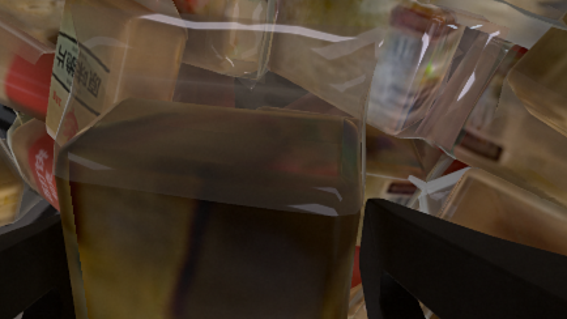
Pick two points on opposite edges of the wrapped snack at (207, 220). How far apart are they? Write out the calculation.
Actual size ≈ 4.2 cm
Edge pixels: (60, 210), (357, 231)
Apparent size = √((357 - 60)² + (231 - 210)²) = 298 px
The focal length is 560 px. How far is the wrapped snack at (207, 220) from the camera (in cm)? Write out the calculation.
Distance from the camera = focal length · actual size / apparent size = 560 · 4.2 / 298 = 7.9 cm
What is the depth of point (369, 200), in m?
0.096
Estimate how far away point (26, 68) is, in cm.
26.4
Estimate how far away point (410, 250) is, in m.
0.074
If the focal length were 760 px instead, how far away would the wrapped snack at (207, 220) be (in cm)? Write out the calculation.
Distance from the camera = focal length · actual size / apparent size = 760 · 4.2 / 298 = 10.7 cm
